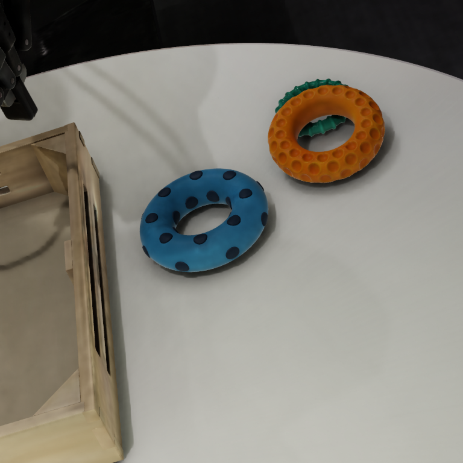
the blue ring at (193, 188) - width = 96 mm
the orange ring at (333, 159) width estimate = 87 mm
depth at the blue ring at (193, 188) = 1011 mm
